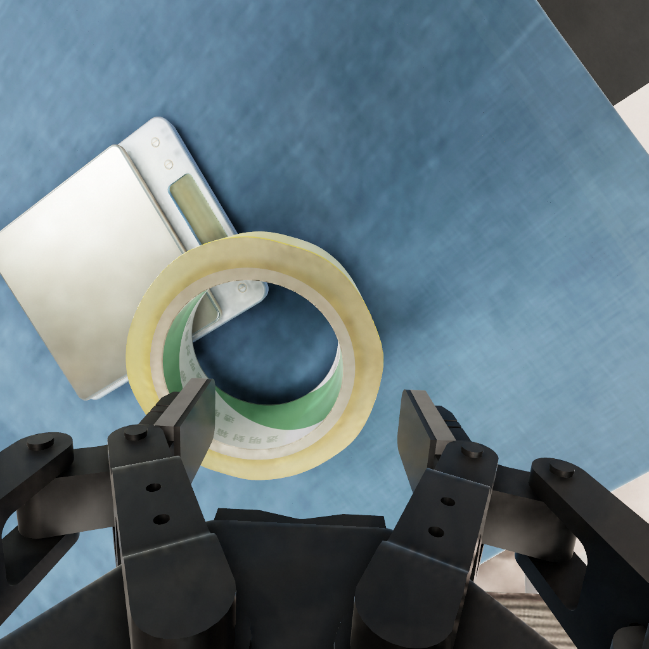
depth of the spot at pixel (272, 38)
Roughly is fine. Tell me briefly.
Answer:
It's roughly 0.22 m from the lens.
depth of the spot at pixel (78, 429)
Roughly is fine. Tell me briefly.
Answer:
It's roughly 0.27 m from the lens.
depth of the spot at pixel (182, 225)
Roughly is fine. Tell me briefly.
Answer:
It's roughly 0.23 m from the lens.
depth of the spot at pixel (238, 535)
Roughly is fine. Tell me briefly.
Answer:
It's roughly 0.08 m from the lens.
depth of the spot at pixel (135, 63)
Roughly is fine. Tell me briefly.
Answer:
It's roughly 0.23 m from the lens.
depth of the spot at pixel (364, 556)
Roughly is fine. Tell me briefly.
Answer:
It's roughly 0.07 m from the lens.
